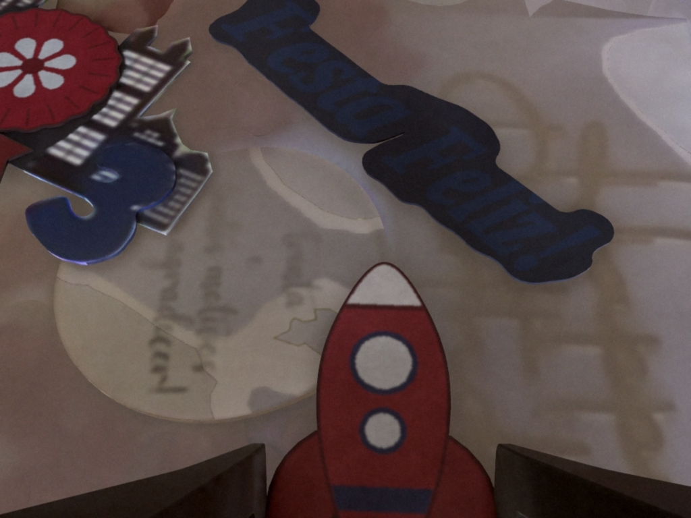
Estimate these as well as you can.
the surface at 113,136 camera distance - 189 millimetres
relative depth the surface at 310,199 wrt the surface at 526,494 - 79 millimetres
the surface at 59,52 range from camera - 205 millimetres
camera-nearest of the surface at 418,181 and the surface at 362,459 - The surface at 362,459
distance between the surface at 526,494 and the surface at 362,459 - 36 millimetres
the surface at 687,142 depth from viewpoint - 187 millimetres
